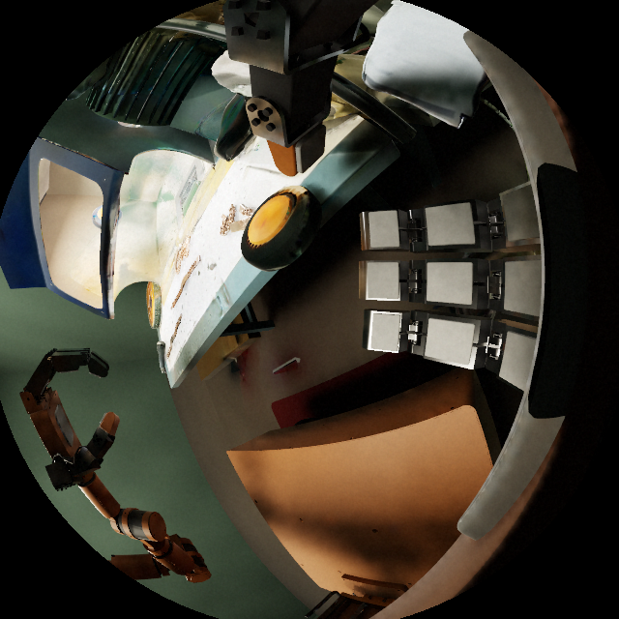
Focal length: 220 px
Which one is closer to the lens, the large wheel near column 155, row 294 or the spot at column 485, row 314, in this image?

the spot at column 485, row 314

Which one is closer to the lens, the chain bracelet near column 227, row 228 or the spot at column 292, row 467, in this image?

the chain bracelet near column 227, row 228

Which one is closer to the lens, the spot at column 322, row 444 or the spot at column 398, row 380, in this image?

the spot at column 322, row 444

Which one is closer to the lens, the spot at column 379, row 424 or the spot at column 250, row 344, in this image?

the spot at column 379, row 424

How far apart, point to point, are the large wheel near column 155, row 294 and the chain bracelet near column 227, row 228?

about 36.7 centimetres

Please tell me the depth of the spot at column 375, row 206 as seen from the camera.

about 38.0 centimetres

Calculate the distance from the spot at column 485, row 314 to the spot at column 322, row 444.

about 41.9 centimetres

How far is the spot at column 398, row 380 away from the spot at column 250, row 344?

about 61.0 centimetres

